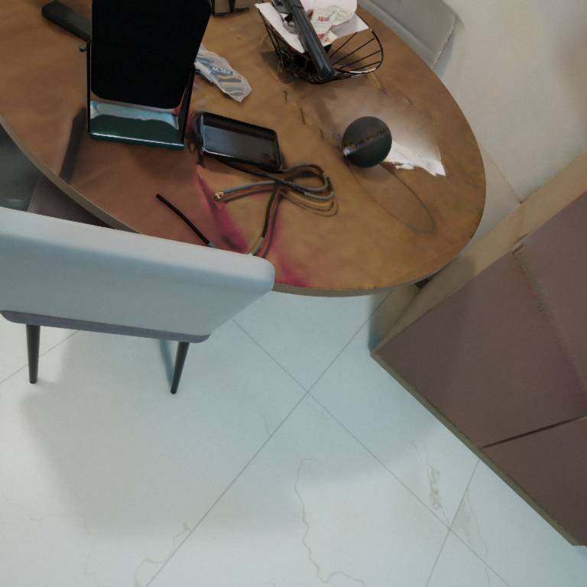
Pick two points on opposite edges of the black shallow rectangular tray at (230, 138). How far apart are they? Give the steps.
True size ≈ 14.9 cm
Endpoints: (201, 133), (278, 148)
Size in the image = √((278 − 201)² + (148 − 133)²) = 78 px
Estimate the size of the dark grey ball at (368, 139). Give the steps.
True size ≈ 10.0 cm
Endpoints: (348, 160), (385, 123)
Size in the image = √((385 − 348)² + (160 − 123)²) = 52 px
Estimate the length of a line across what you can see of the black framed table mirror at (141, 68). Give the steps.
True size ≈ 15.1 cm
Endpoints: (86, 61), (194, 75)
Size in the image = √((194 − 86)² + (75 − 61)²) = 109 px
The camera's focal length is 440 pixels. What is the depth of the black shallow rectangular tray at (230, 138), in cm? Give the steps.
Distance from the camera = focal length × true size ÷ size in the image = 440 × 14.9 ÷ 78 = 84.1 cm
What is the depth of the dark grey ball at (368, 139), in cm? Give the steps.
Distance from the camera = focal length × true size ÷ size in the image = 440 × 10.0 ÷ 52 = 84.6 cm
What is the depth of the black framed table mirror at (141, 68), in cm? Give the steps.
Distance from the camera = focal length × true size ÷ size in the image = 440 × 15.1 ÷ 109 = 61.0 cm
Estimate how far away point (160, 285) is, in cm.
57.2
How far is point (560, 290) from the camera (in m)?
1.070
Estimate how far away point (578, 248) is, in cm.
99.3
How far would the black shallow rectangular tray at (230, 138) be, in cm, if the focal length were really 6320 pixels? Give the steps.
Distance from the camera = focal length × true size ÷ size in the image = 6320 × 14.9 ÷ 78 = 1207.3 cm
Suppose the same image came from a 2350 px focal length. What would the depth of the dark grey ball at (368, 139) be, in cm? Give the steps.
Distance from the camera = focal length × true size ÷ size in the image = 2350 × 10.0 ÷ 52 = 451.9 cm
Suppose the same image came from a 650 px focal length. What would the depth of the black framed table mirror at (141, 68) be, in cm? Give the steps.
Distance from the camera = focal length × true size ÷ size in the image = 650 × 15.1 ÷ 109 = 90.0 cm
